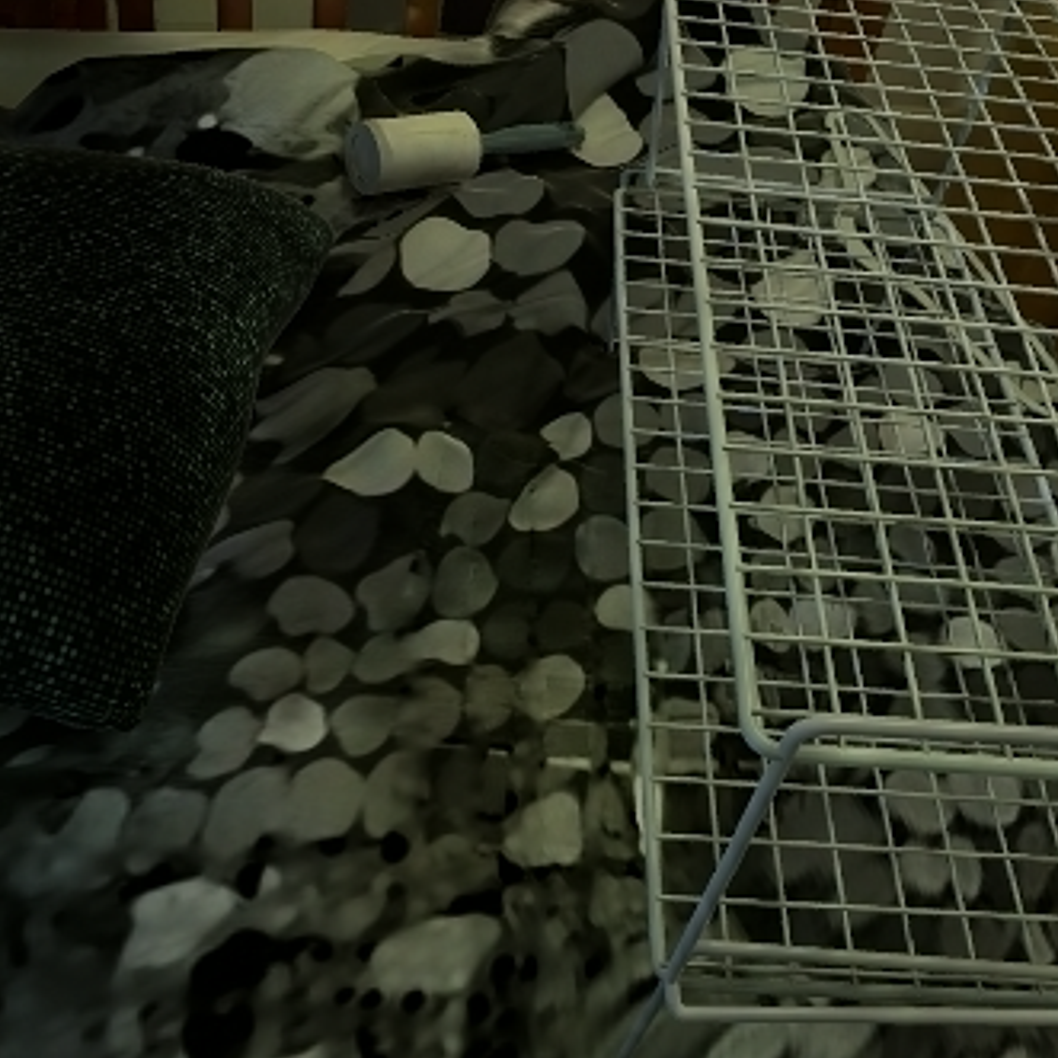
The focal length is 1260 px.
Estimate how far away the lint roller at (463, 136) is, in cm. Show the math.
Actual size: about 5.6 cm
Opposite edges: (460, 112), (469, 178)
Size in pixels = sqrt((469 - 460)^2 + (178 - 112)^2) = 67 px
Distance from the camera = focal length * actual size / size in pixels = 1260 * 5.6 / 67 = 105.3 cm
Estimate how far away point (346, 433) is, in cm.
88.6
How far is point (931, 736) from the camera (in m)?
0.373
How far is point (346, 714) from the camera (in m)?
0.742
